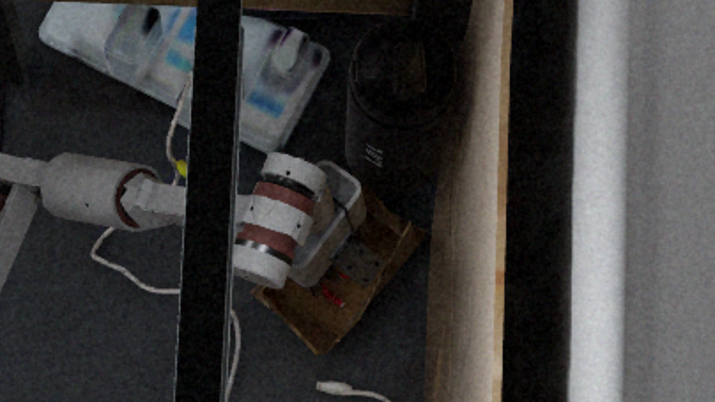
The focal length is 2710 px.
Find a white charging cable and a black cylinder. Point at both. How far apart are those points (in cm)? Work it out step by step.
White charging cable: at (340, 386), depth ≈ 241.1 cm
Black cylinder: at (406, 154), depth ≈ 232.8 cm
Offset in the image plane ≈ 20.8 cm
Depth offset = 241.1 - 232.8 = 8.3 cm
Straight-line distance = √(offset in the image plane² + depth offset²) = √(20.8² + 8.3²) = 22.4 cm
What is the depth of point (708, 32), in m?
1.209
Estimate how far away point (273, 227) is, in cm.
197.4
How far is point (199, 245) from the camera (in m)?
1.465
